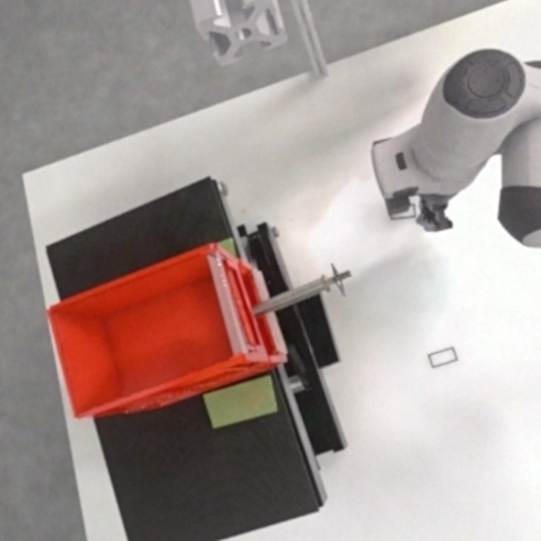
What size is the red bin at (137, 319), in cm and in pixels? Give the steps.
Real size ≈ 17.6 cm
Edges: (60, 365), (248, 299)
Size in the image = √((248 − 60)² + (365 − 299)²) = 199 px
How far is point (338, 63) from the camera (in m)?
0.918
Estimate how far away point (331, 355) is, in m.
0.844
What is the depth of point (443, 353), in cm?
83.7
